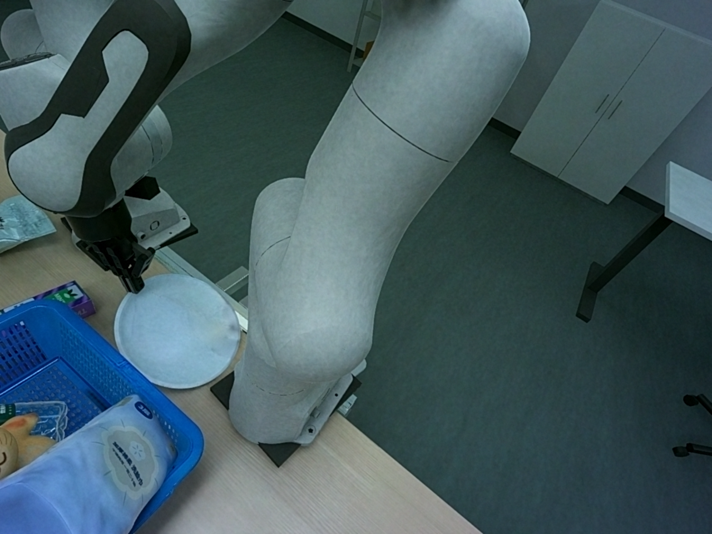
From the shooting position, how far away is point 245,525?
547 millimetres

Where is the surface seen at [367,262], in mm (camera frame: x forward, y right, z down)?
(349, 10, -4)

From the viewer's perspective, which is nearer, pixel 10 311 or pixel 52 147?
pixel 52 147

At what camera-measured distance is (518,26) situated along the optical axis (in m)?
0.258

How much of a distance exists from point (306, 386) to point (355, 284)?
0.844ft

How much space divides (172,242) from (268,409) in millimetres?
474

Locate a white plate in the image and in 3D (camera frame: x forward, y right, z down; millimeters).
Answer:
[199,324], at (716, -284, 103)

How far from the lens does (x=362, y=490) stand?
2.025ft

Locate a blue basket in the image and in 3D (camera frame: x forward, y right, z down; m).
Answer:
(47, 327), at (0.601, -0.469, 0.093)

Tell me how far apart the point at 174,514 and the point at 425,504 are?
37.0cm

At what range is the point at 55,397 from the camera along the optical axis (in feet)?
1.947

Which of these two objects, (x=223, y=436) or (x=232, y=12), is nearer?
(x=232, y=12)

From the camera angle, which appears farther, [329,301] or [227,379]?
[227,379]

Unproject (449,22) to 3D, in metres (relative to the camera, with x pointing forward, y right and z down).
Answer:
(0.252, 0.059, -0.156)

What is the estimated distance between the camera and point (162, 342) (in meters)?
0.661

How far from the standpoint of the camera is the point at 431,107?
0.897ft

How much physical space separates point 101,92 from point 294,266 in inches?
8.40

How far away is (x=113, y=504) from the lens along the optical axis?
0.375 metres

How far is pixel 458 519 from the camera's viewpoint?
2.047ft
